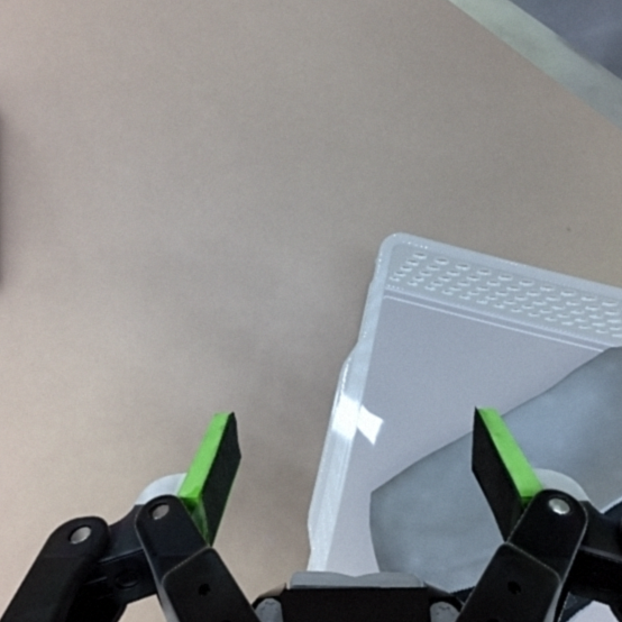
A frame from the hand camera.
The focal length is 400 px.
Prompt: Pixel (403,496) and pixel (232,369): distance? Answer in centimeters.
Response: 12.4

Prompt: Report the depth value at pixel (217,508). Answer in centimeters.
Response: 12.6

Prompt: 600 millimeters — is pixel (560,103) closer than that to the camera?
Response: Yes

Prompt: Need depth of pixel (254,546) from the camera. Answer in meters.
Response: 0.247

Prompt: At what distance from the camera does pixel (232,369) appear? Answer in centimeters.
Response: 25.8

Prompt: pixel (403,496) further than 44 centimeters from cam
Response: No

